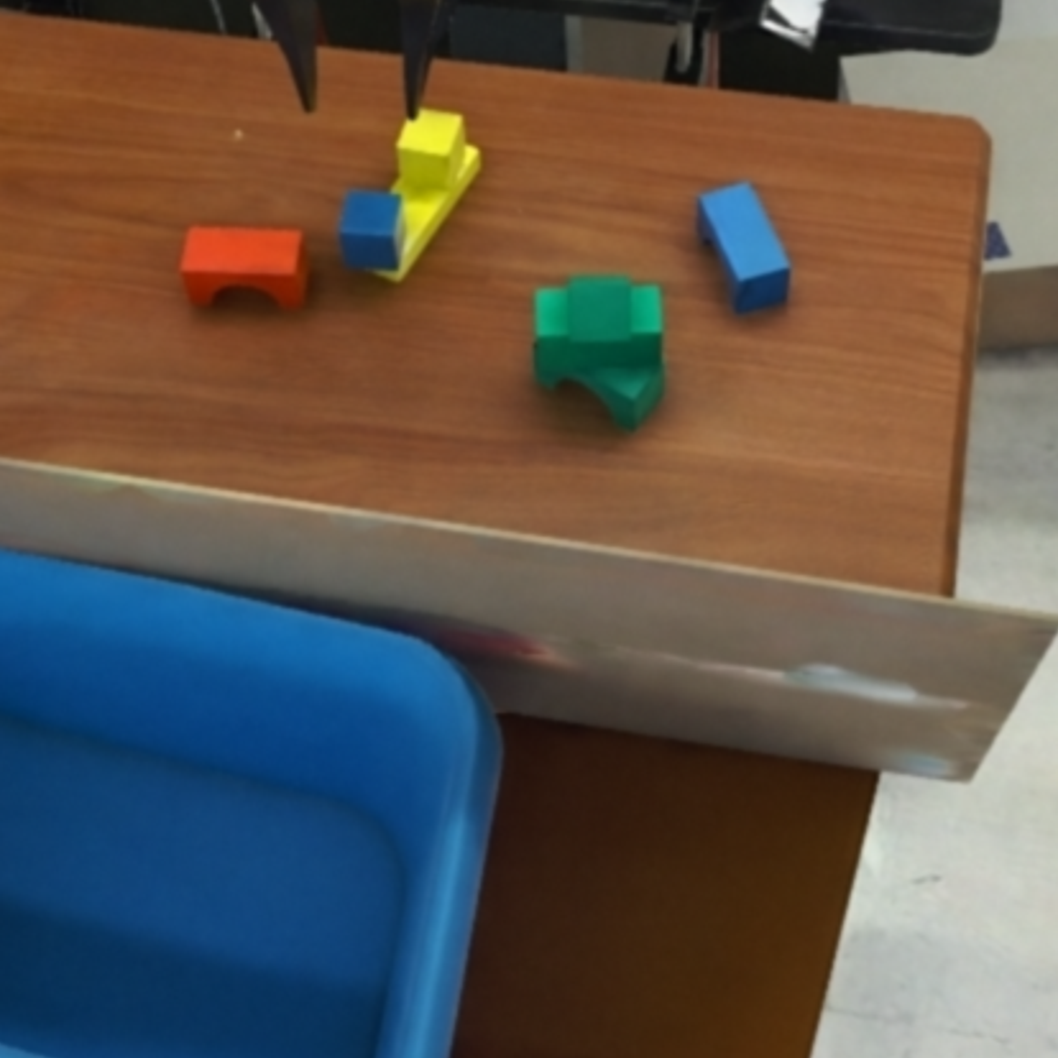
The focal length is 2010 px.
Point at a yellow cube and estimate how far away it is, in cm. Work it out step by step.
Pixel: (430, 157)
Edges: (424, 188), (437, 112)
Size in the image = √((437 − 424)² + (188 − 112)²) = 77 px
Physical size ≈ 4.0 cm
Depth = focal length × physical size ÷ size in the image = 2010 × 4.0 ÷ 77 = 104.4 cm
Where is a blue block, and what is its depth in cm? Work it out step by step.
Pixel: (369, 244)
Edges: (371, 191), (371, 267)
Size in the image = 267 − 191 = 76 px
Physical size ≈ 3.9 cm
Depth = focal length × physical size ÷ size in the image = 2010 × 3.9 ÷ 76 = 103.1 cm
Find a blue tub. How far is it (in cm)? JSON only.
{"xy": [185, 839], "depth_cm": 103.2}
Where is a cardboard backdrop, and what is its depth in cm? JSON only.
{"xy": [507, 629], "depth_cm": 91.3}
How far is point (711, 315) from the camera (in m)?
1.033
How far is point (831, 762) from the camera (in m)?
1.043
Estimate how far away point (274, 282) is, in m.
1.030
